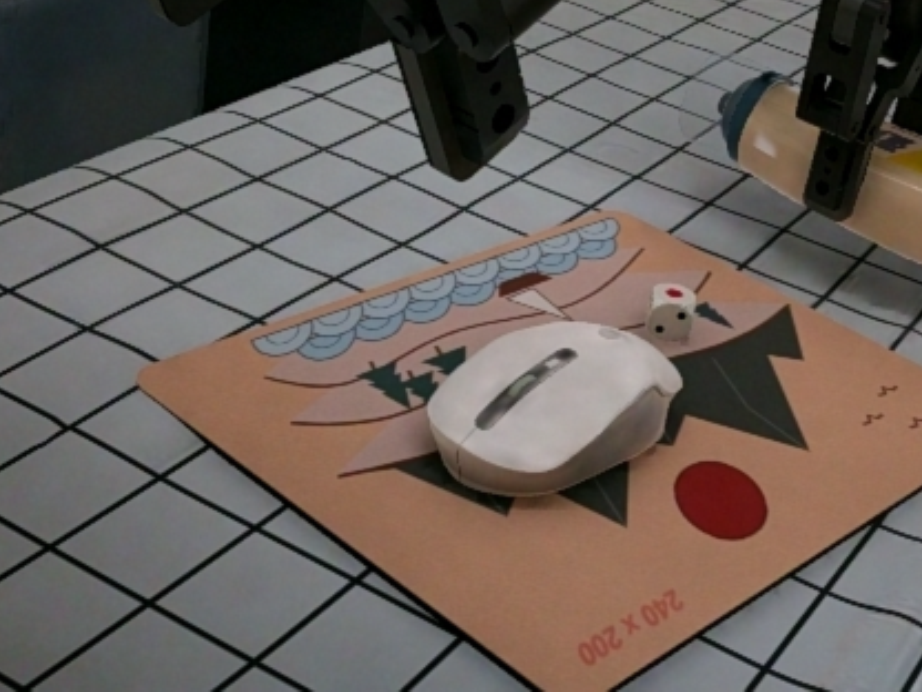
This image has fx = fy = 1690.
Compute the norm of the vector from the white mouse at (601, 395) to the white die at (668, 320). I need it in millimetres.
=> 103
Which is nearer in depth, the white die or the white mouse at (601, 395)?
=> white mouse
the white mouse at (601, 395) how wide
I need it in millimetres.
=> 58
